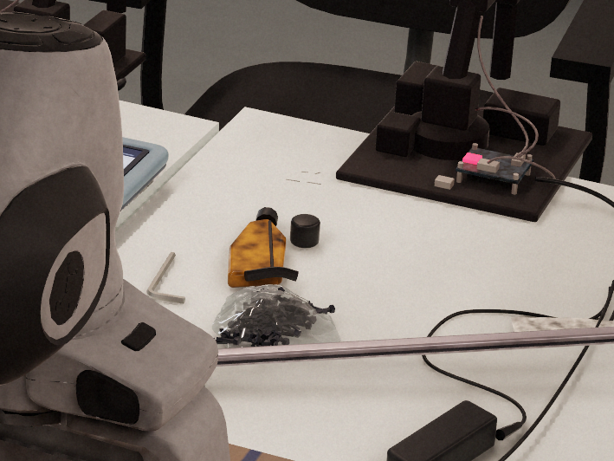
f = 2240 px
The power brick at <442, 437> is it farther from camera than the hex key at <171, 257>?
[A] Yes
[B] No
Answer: [B]
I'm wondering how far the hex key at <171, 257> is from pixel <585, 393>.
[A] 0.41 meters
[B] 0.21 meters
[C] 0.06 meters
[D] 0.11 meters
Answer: [A]
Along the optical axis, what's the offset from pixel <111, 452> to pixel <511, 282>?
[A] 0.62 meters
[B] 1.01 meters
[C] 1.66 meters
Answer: [B]
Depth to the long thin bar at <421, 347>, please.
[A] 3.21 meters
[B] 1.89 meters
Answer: [B]
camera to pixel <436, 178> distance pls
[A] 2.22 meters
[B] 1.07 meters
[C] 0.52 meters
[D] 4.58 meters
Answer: [A]
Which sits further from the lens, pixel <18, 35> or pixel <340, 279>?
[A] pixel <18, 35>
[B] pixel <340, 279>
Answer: [B]
